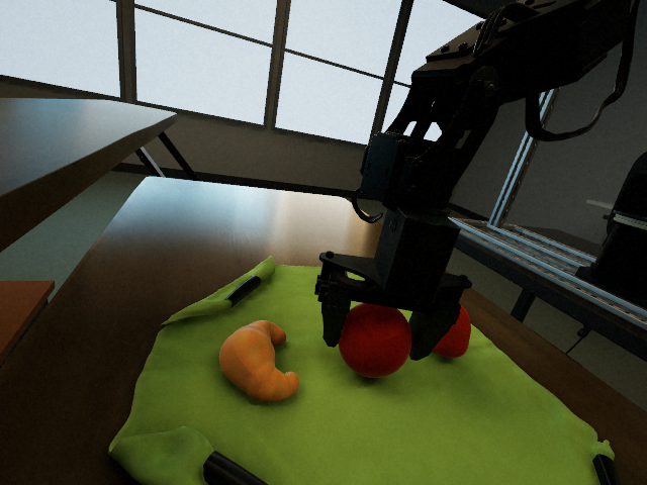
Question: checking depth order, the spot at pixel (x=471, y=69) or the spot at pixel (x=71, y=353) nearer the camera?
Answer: spot at pixel (x=471, y=69)

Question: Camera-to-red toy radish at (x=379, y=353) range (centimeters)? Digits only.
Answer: 19.0

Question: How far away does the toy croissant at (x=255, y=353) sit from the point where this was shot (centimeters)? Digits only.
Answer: 18.4

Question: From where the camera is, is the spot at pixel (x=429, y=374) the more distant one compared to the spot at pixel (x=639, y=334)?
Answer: no

